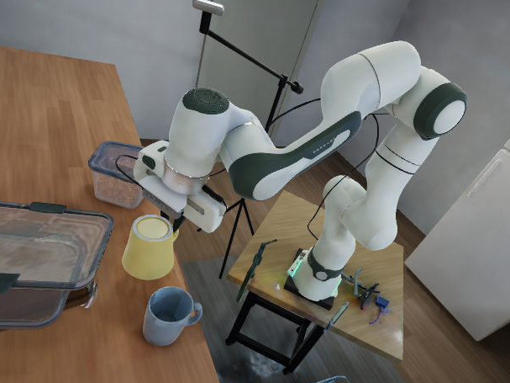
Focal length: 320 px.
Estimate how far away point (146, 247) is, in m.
0.64
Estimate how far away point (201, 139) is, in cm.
50.7
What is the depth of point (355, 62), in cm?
57.0
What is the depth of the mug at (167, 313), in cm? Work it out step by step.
Real size ≈ 12.1 cm
Edge pixels: (144, 337), (188, 293)
Size in the image = √((188 - 144)² + (337 - 293)²) = 62 px
Depth = focal length × real size / size in the image = 320 × 12.1 / 62 = 62.5 cm
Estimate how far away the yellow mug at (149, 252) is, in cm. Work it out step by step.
Real size ≈ 13.9 cm
Edge pixels: (142, 279), (161, 216)
Size in the image = √((161 - 142)² + (279 - 216)²) = 66 px
Depth = focal length × real size / size in the image = 320 × 13.9 / 66 = 67.4 cm
